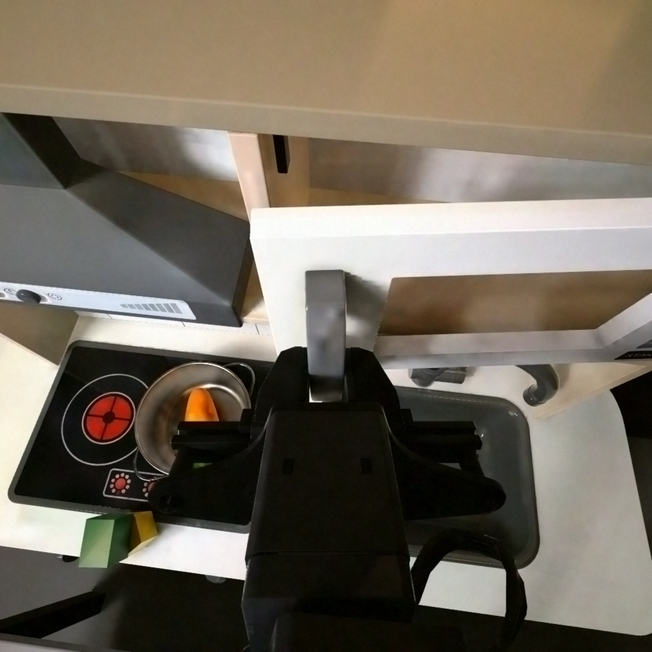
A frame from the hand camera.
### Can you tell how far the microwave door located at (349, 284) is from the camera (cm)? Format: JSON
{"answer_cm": 14.2}

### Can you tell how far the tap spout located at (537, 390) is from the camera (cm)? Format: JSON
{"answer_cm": 40.3}

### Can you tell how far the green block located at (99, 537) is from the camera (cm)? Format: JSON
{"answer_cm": 35.7}

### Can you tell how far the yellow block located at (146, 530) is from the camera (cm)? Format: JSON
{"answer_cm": 40.6}

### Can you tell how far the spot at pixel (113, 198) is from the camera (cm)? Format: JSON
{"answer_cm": 22.2}

